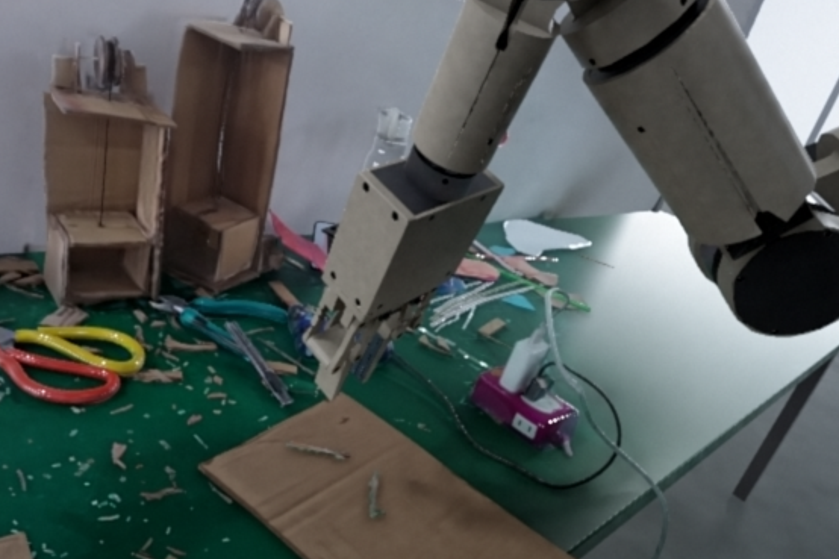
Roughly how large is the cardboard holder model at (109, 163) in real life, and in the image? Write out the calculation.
True size ≈ 27.4 cm
Opposite edges: (109, 39), (109, 301)
Size in pixels = 301 - 39 = 262 px
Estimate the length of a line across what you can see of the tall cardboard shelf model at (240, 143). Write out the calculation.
True size ≈ 12.6 cm
Opposite edges: (169, 133), (280, 149)
Size in pixels = sqrt((280 - 169)^2 + (149 - 133)^2) = 112 px
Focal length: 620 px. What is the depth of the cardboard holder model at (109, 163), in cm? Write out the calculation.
Depth = focal length * true size / size in pixels = 620 * 27.4 / 262 = 64.8 cm
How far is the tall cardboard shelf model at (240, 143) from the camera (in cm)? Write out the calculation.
Depth = focal length * true size / size in pixels = 620 * 12.6 / 112 = 69.8 cm
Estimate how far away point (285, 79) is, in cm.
71.7
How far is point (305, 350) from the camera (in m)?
0.708
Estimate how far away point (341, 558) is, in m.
0.461
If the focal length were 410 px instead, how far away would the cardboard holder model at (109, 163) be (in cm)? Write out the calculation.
Depth = focal length * true size / size in pixels = 410 * 27.4 / 262 = 42.9 cm
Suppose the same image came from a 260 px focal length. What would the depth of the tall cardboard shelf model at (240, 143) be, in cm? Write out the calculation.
Depth = focal length * true size / size in pixels = 260 * 12.6 / 112 = 29.2 cm
